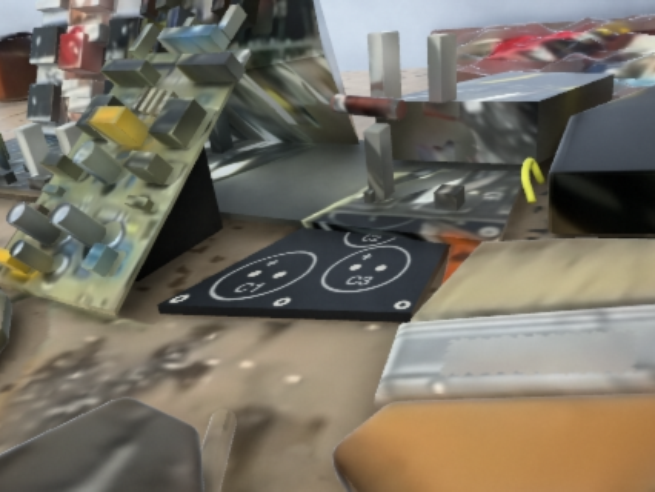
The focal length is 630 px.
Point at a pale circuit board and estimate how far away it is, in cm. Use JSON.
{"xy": [66, 226], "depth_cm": 18.1}
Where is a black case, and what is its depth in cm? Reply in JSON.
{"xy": [625, 172], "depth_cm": 18.6}
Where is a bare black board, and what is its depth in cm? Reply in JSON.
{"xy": [325, 280], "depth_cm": 18.2}
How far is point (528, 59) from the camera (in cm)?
37.6
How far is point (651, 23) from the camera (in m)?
0.38
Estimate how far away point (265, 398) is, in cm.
14.4
